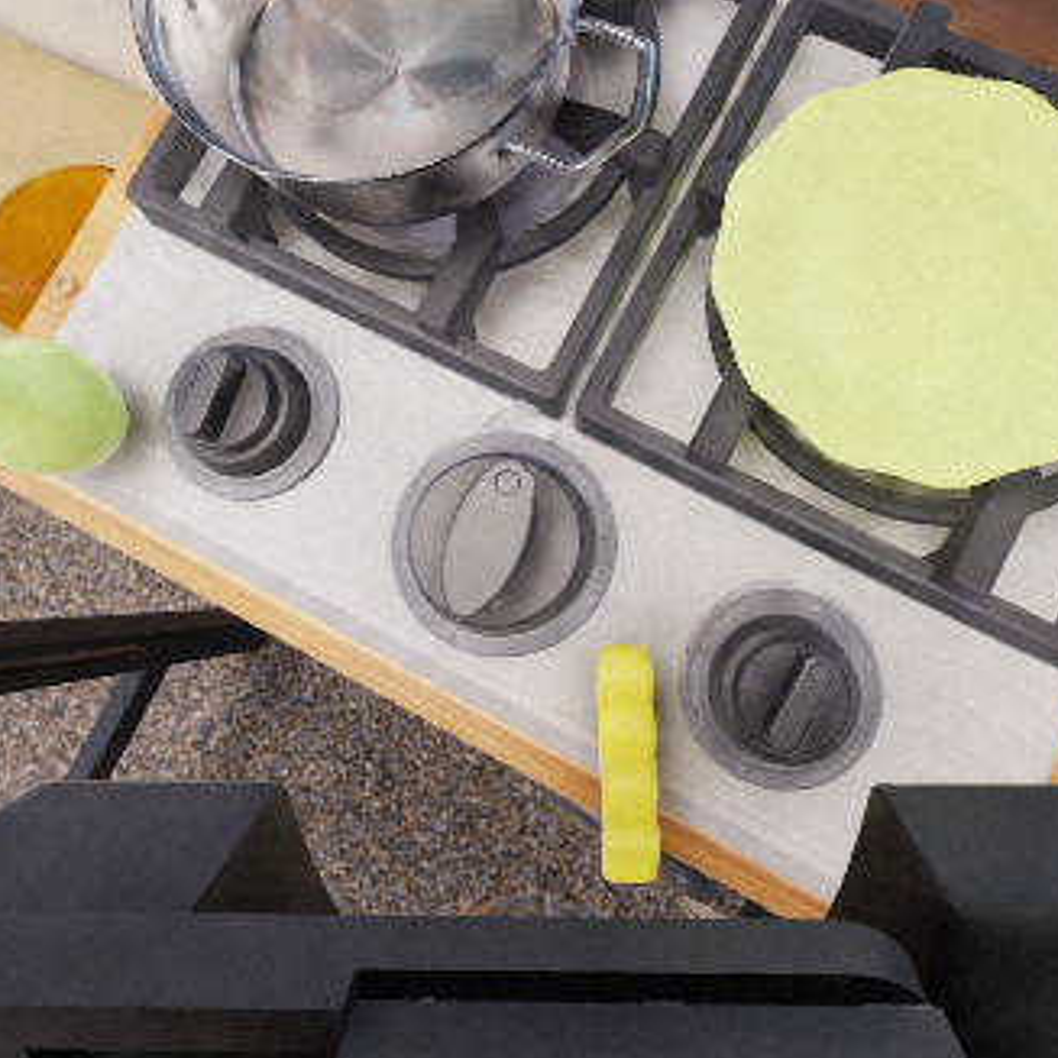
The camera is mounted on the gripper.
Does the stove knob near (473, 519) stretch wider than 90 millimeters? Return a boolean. false
